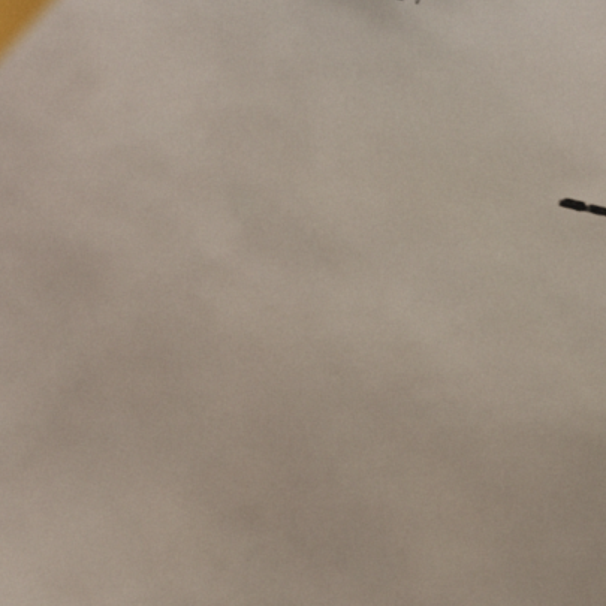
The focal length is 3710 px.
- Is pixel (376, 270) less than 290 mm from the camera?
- Nope
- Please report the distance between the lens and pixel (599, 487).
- Roughly 447 mm from the viewpoint.
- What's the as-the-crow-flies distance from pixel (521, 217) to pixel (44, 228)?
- Roughly 64 mm in a straight line.
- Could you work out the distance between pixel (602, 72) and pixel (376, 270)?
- Estimated: 58 mm.
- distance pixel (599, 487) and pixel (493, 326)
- Best guess: 30 mm.
